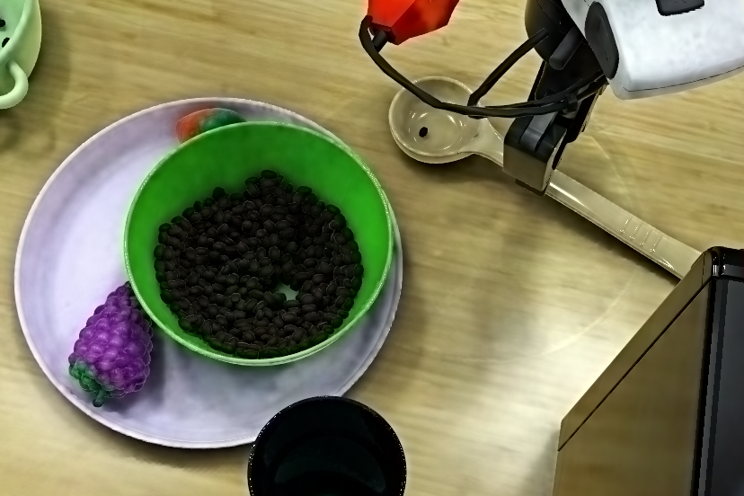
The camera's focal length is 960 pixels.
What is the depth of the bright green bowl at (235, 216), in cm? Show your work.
True size: about 15.8 cm
Opposite edges: (133, 200), (383, 284)
Apparent size = sqrt((383 - 133)^2 + (284 - 200)^2) = 264 px
Distance = focal length * true size / apparent size = 960 * 15.8 / 264 = 57.5 cm
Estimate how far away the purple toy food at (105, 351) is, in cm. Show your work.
True size: about 5.6 cm
Opposite edges: (69, 373), (150, 325)
Apparent size = sqrt((150 - 69)^2 + (373 - 325)^2) = 94 px
Distance = focal length * true size / apparent size = 960 * 5.6 / 94 = 57.2 cm
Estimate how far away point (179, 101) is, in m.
0.651
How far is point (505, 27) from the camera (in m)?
0.707
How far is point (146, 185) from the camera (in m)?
0.579
